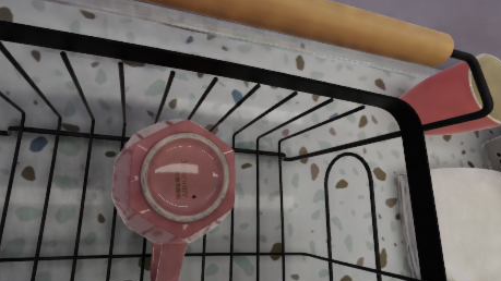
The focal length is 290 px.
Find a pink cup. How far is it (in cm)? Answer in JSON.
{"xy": [155, 179], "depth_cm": 15.1}
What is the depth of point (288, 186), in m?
0.33
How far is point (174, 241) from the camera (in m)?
0.16
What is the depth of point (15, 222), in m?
0.24
